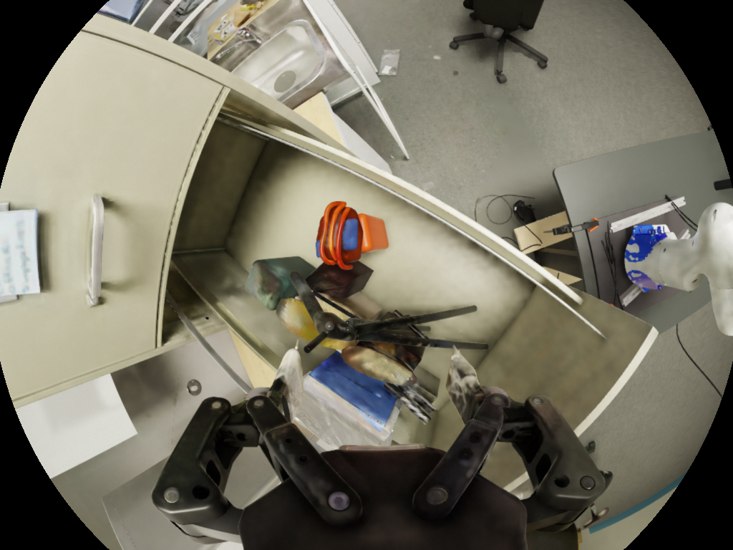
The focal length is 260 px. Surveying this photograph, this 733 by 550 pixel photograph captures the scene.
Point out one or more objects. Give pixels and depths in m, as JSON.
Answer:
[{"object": "chair", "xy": [494, 23], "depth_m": 0.704}, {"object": "small black tripod", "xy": [360, 327], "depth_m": 0.278}]

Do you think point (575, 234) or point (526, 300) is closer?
point (526, 300)

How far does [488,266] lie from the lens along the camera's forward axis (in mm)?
406

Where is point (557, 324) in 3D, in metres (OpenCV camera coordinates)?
(0.230, 0.059, 0.249)

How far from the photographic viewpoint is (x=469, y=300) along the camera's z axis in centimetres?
42.4

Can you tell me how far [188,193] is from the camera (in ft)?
1.389

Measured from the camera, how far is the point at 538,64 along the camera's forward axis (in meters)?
0.998

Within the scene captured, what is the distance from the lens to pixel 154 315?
0.833 ft

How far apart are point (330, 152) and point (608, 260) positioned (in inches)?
29.24

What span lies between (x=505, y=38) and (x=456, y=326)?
71.18 inches

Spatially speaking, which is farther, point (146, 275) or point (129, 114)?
point (146, 275)

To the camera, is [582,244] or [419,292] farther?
[582,244]

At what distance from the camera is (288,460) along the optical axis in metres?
0.061

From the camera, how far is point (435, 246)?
0.433 metres

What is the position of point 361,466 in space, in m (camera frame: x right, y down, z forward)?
(-0.001, 0.060, 0.067)

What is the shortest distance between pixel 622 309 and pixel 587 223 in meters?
0.286

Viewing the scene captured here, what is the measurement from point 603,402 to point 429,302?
0.340m

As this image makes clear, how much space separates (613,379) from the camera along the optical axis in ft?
0.385
